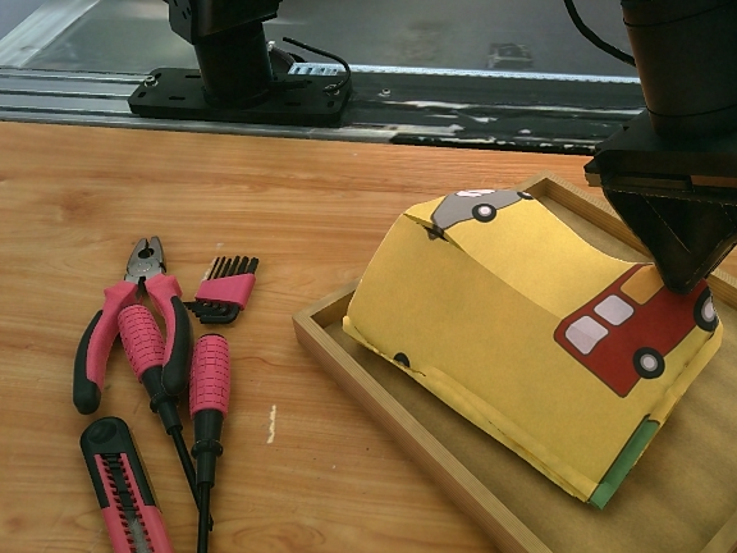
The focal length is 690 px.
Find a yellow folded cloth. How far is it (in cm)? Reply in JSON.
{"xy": [576, 375], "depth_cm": 35.2}
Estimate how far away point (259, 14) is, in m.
0.577
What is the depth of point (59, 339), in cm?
44.6
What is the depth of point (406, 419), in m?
0.370
